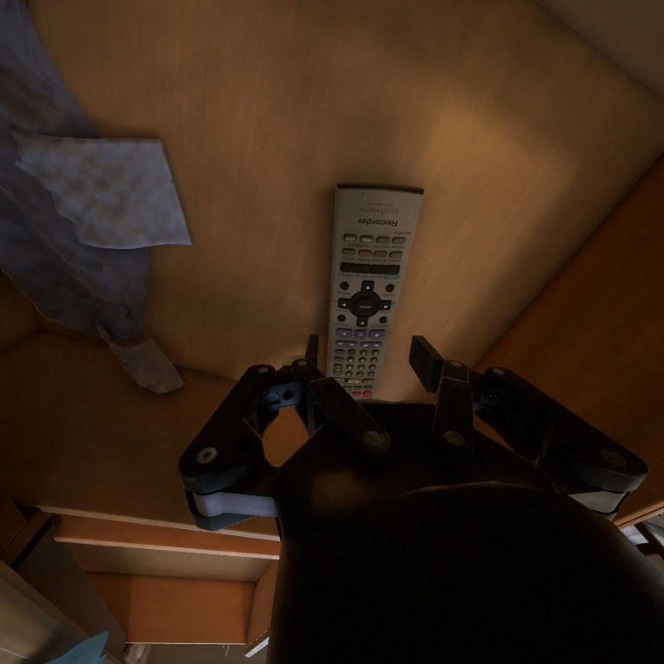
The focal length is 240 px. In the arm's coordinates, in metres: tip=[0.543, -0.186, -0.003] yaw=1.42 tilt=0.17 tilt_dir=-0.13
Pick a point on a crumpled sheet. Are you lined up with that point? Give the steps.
Crumpled sheet: pixel (86, 247)
Spot straight below the gripper: (359, 326)
Gap right in the picture ≈ -0.187 m
Gap up in the picture ≈ 0.058 m
Picture right, in the arm's axes = (cos(yaw), sin(yaw)) = (cos(1.42), sin(1.42)) = (0.150, 0.989)
Picture up, in the arm's axes = (-sin(yaw), cos(yaw)) = (-0.989, 0.150)
Move = gap right * picture right + gap up * picture up = -0.187 * (0.150, 0.989) + 0.058 * (-0.989, 0.150) = (-0.085, -0.176) m
Target = tip + move = (0.543, -0.186) + (-0.085, -0.176) = (0.458, -0.362) m
Distance to move = sqrt((-0.085)^2 + (-0.176)^2) = 0.195 m
Lined up (within 0.02 m)? 0.195 >= 0.02, so no
